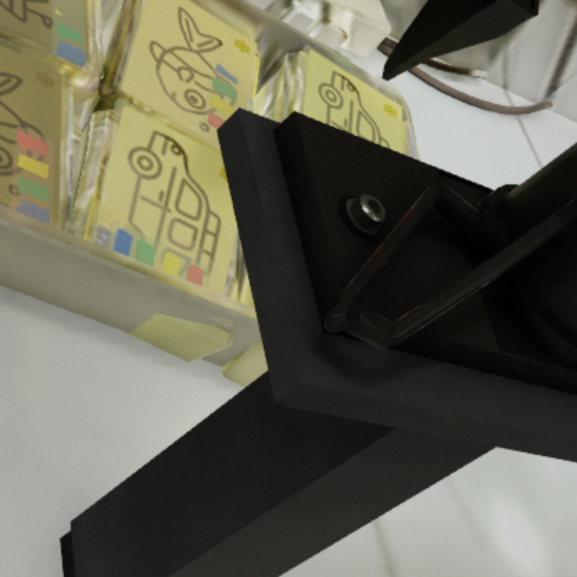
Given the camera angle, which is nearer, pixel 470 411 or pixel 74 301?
pixel 470 411

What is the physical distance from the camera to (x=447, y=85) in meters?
1.084

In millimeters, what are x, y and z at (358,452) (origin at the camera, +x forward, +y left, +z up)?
(412, -24, -57)

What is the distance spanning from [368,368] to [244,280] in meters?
0.380

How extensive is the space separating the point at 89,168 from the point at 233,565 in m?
0.265

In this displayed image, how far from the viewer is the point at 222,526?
0.461 meters

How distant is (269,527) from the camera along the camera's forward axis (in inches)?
17.98

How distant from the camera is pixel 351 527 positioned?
18.69 inches

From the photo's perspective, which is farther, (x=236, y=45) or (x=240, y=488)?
(x=236, y=45)

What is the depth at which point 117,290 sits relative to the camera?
61.6cm

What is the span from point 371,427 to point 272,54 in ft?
1.538

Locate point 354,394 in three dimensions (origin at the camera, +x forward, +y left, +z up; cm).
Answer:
(32.0, -1.8, -2.9)

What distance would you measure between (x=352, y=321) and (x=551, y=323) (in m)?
0.094

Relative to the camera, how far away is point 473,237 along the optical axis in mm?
371

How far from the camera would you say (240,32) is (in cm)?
80.8

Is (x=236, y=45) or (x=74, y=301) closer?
(x=74, y=301)

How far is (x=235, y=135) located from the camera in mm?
357
